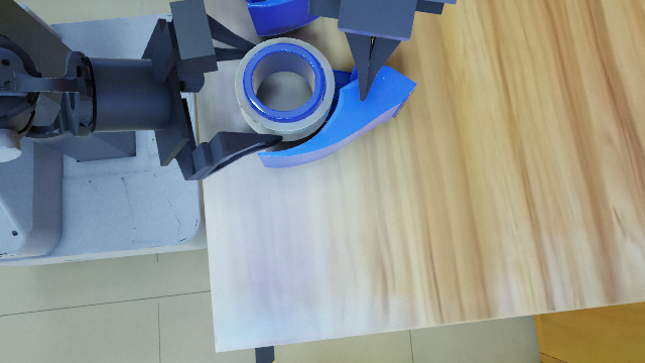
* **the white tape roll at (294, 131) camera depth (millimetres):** 440
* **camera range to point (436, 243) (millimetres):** 461
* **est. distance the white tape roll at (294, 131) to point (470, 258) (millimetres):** 202
